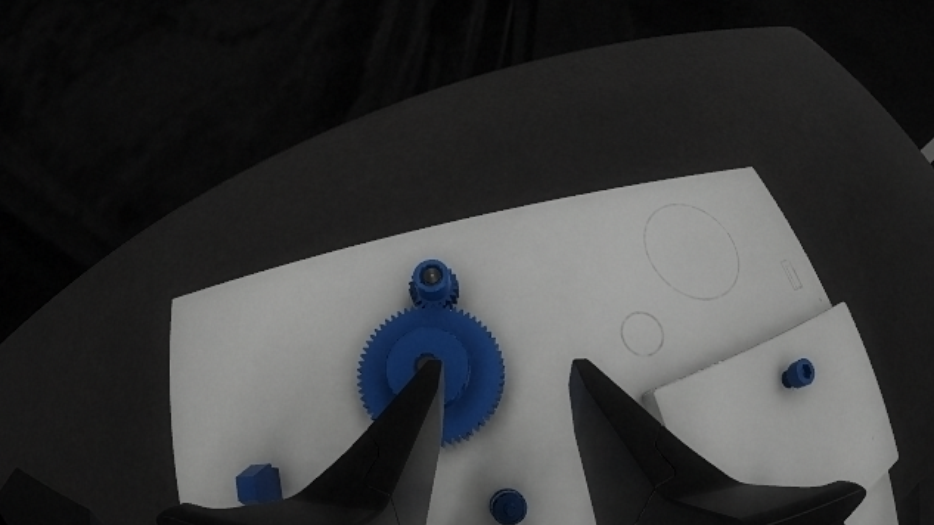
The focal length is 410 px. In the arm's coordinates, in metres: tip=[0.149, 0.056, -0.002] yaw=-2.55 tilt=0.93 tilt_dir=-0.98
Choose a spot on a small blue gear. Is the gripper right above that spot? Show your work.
Small blue gear: at (428, 294)
Spot straight below the gripper: (498, 408)
Offset right in the image ~ -0.030 m
Offset up in the image ~ 0.045 m
Image right, in the arm's axes = (cos(yaw), sin(yaw)) = (cos(-2.55), sin(-2.55)) = (-0.830, -0.558)
Image up, in the arm's axes = (-sin(yaw), cos(yaw)) = (0.558, -0.830)
Move = offset right * image right + offset up * image up = -0.030 * (-0.830, -0.558) + 0.045 * (0.558, -0.830) = (0.050, -0.021) m
Goal = tip + move = (0.149, 0.056) + (0.050, -0.021) = (0.199, 0.035) m
Distance to move = sqrt(0.050**2 + (-0.021)**2) = 0.054 m
Lined up (within 0.02 m)? 0.054 >= 0.02, so no
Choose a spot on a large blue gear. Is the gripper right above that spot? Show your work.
Large blue gear: at (484, 362)
Spot straight below the gripper: (498, 408)
Offset right in the image ~ -0.006 m
Offset up in the image ~ 0.017 m
Image right, in the arm's axes = (cos(yaw), sin(yaw)) = (cos(-2.55), sin(-2.55)) = (-0.830, -0.558)
Image up, in the arm's axes = (-sin(yaw), cos(yaw)) = (0.558, -0.830)
Move = offset right * image right + offset up * image up = -0.006 * (-0.830, -0.558) + 0.017 * (0.558, -0.830) = (0.014, -0.011) m
Goal = tip + move = (0.149, 0.056) + (0.014, -0.011) = (0.163, 0.045) m
Distance to move = sqrt(0.014**2 + (-0.011)**2) = 0.018 m
Lined up (within 0.02 m)? 0.018 < 0.02, so yes
